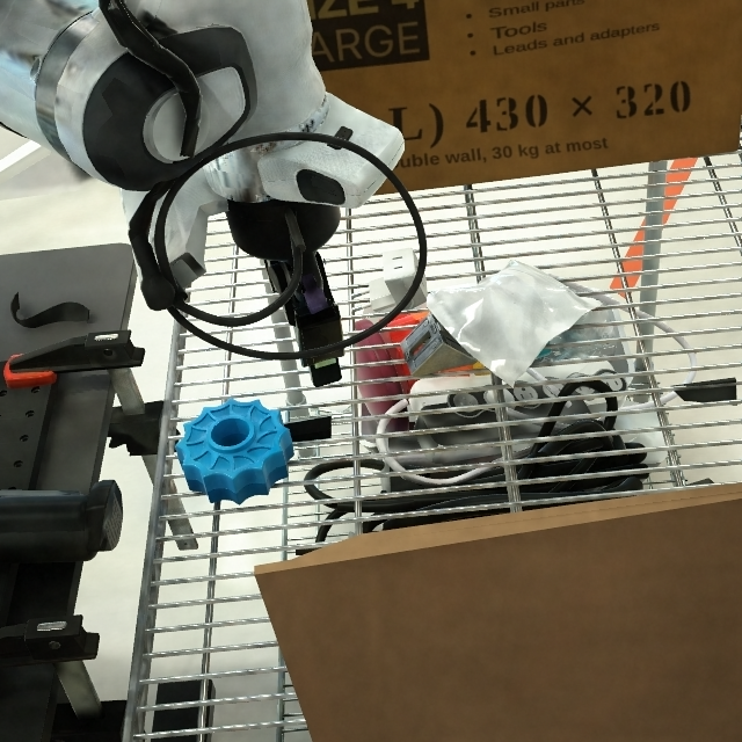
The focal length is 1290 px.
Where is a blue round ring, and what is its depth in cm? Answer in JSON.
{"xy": [230, 435], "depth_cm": 96.2}
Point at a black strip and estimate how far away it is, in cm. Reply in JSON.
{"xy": [71, 312], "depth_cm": 105.6}
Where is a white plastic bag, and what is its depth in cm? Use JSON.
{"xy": [481, 319], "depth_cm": 99.8}
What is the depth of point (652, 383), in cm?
99.4
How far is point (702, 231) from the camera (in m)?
2.22
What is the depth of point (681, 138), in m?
1.17
